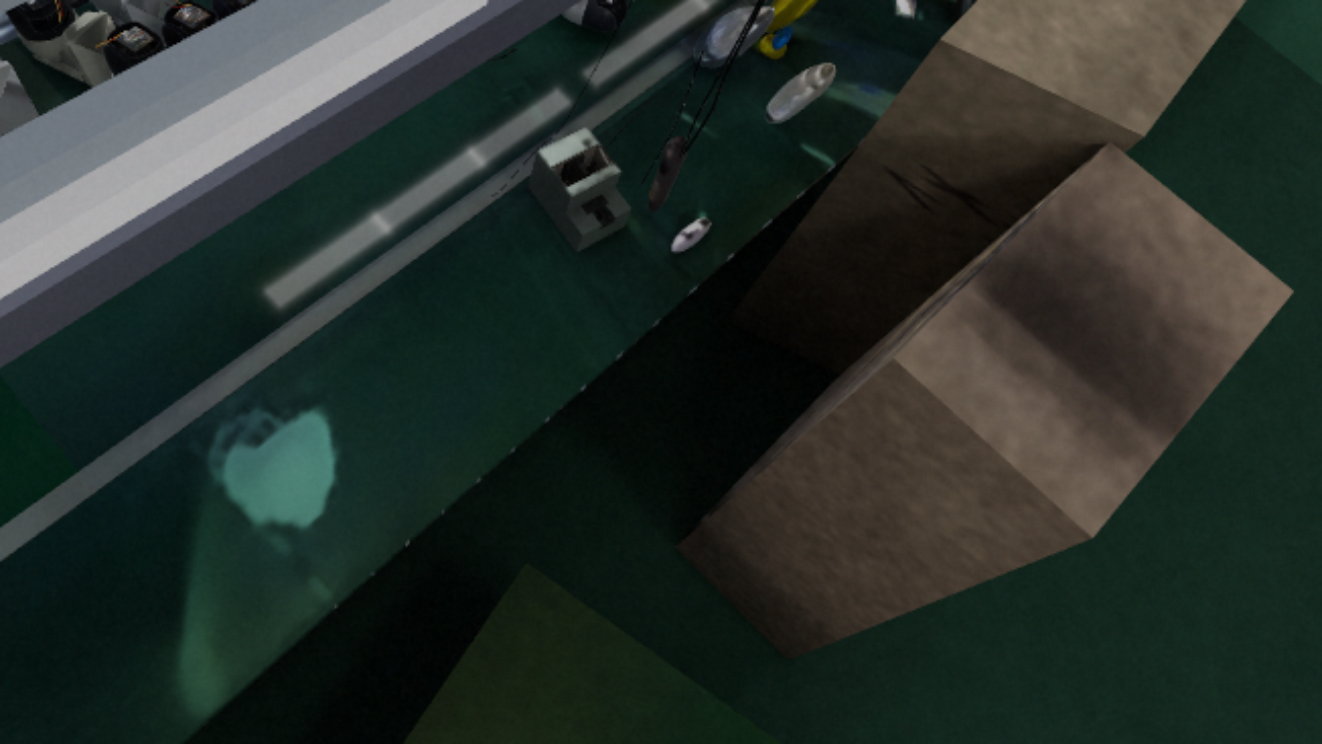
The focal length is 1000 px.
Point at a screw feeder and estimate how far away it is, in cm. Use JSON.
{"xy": [572, 195], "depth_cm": 197.1}
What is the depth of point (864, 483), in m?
1.856
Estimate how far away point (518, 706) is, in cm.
187.7
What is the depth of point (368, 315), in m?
1.933
